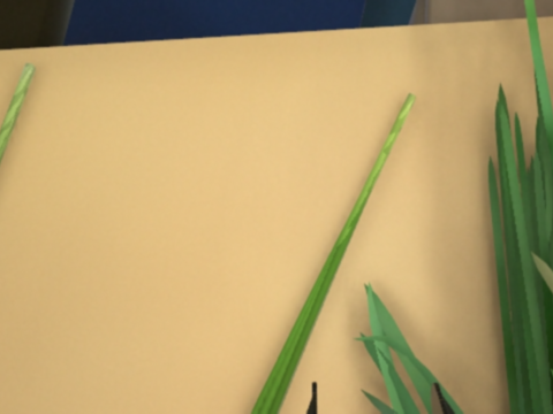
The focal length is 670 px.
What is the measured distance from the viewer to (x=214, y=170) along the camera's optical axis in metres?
0.266

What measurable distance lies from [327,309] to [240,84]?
0.103 metres

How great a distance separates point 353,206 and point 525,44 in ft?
0.377

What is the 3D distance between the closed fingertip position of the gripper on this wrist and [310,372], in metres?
0.119

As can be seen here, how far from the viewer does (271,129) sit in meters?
0.274

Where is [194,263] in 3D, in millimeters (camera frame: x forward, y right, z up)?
(251, -31, -21)

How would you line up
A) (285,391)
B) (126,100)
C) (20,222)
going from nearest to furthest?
1. (285,391)
2. (20,222)
3. (126,100)

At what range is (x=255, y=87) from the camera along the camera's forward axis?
282 mm

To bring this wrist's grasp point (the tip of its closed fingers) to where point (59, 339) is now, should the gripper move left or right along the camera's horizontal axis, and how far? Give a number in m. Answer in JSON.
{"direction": "left", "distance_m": 0.094}

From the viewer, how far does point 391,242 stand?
25.7cm

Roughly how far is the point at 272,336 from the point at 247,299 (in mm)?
17

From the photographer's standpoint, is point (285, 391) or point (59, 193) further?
point (59, 193)

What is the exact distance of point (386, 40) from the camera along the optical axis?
293 millimetres

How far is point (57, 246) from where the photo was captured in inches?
9.91

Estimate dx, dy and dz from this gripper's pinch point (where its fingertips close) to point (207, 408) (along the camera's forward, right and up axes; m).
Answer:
(0.110, -0.041, -0.036)

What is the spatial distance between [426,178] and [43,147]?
15.3 centimetres

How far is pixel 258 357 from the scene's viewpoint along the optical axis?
0.782 ft

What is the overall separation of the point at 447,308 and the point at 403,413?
0.046 meters

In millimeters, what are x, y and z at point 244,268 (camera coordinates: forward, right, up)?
(251, -12, -23)

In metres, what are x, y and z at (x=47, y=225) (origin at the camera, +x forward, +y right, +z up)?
(0.255, -0.086, -0.007)

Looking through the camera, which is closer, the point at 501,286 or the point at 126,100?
the point at 501,286

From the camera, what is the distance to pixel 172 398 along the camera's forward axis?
0.232m

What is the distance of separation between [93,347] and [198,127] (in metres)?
0.095

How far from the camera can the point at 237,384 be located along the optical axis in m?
0.234

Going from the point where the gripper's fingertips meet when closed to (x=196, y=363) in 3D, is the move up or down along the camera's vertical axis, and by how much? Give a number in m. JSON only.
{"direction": "down", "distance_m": 0.022}

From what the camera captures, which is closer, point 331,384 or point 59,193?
point 331,384

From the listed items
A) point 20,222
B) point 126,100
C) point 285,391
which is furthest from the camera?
point 126,100
